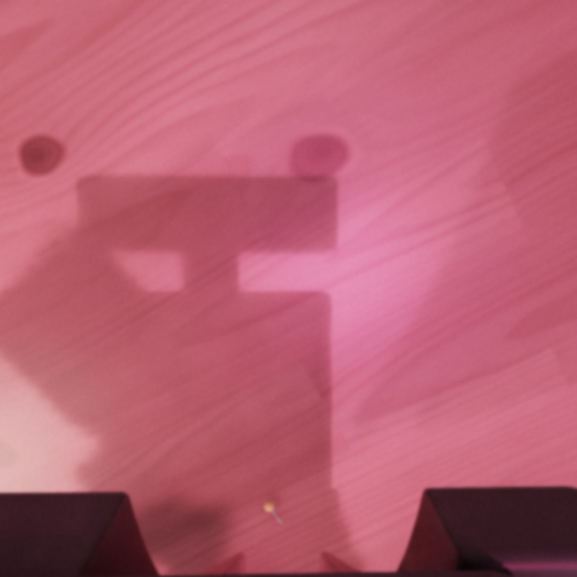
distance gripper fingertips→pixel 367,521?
7.0 centimetres.
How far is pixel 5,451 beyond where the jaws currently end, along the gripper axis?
5.6 centimetres.
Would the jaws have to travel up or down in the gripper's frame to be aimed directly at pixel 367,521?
Down.
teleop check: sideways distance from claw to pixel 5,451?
12.5 centimetres left.
